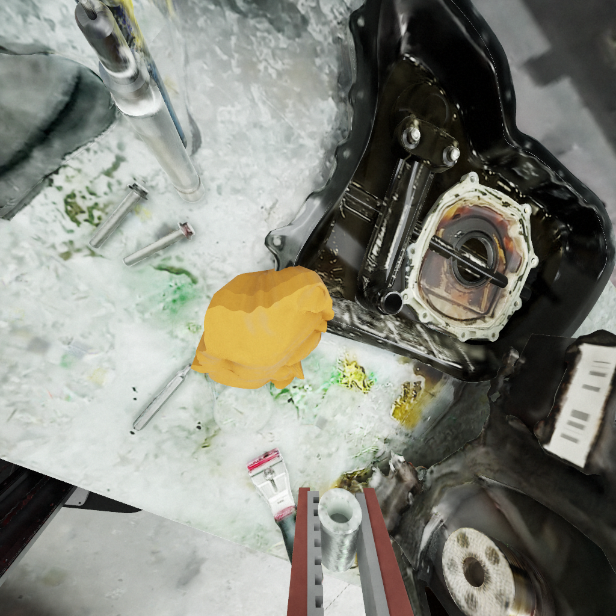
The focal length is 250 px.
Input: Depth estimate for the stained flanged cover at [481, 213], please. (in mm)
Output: 296 mm
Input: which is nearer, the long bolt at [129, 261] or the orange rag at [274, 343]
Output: the orange rag
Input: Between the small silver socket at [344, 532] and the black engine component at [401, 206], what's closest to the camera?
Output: the small silver socket
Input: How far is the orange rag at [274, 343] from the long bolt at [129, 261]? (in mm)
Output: 157 mm
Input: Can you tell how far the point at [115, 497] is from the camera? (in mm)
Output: 250 mm
